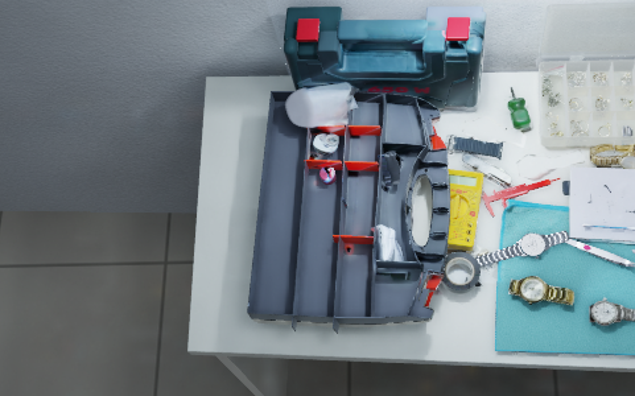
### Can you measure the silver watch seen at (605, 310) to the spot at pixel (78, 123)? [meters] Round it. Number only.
1.1

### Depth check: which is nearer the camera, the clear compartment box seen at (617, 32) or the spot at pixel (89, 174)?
clear compartment box seen at (617, 32)

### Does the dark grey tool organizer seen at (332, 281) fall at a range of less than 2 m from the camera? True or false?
true

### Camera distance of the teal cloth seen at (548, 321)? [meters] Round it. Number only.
1.5

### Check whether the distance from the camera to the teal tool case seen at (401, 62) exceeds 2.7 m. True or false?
false

